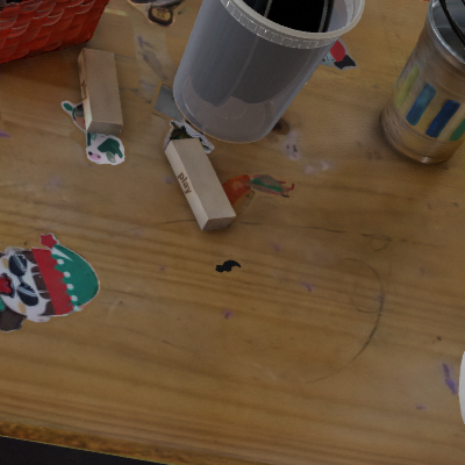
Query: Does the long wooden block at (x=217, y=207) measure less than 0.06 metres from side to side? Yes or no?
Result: yes
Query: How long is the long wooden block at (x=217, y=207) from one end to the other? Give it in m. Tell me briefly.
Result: Around 0.08 metres long.
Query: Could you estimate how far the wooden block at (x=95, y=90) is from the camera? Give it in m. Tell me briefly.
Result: The depth is 1.38 metres.
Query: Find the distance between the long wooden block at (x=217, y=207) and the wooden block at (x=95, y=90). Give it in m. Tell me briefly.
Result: Straight line: 0.13 metres.
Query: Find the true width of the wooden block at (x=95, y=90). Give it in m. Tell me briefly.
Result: It's about 0.03 metres across.
